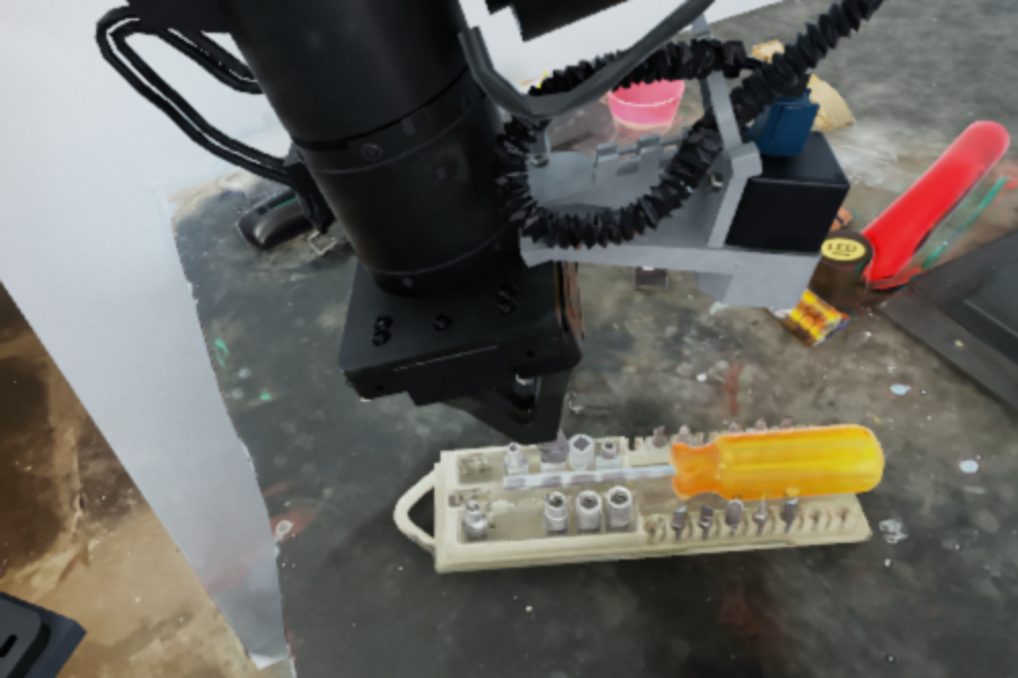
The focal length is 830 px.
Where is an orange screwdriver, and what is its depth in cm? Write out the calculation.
Pixel: (738, 459)
Edge pixels: (503, 484), (882, 456)
Apparent size = sqrt((882 - 503)^2 + (484 - 456)^2) = 380 px
Actual size ≈ 16.5 cm
Distance = focal length * actual size / apparent size = 830 * 16.5 / 380 = 36.0 cm
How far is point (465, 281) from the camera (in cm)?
24.0
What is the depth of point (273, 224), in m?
0.575
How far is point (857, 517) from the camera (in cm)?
36.1
